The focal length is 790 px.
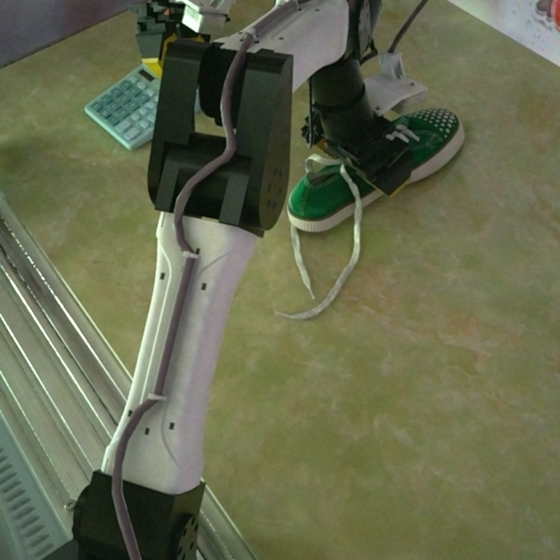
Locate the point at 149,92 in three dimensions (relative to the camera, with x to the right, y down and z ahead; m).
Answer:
(-0.178, -0.255, 1.082)

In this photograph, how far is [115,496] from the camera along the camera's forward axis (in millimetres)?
535

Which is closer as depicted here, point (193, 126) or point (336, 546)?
point (193, 126)

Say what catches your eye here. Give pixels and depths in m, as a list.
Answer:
- lace [340,282]: 0.876 m

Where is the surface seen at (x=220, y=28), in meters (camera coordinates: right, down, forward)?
(-0.077, -0.325, 1.023)

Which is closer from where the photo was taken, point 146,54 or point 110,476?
point 110,476

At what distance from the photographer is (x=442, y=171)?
973mm

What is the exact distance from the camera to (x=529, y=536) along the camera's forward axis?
687mm

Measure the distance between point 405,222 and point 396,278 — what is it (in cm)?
8.5

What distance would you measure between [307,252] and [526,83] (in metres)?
0.406

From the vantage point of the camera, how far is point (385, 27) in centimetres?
116.8

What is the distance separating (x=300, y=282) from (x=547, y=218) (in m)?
0.295

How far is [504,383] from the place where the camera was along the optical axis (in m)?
0.783

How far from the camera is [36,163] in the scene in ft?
3.450

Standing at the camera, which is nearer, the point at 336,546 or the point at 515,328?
the point at 336,546

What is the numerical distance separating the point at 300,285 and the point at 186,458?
1.146ft

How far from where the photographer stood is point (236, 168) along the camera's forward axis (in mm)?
558

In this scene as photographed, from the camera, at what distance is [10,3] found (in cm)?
124.7
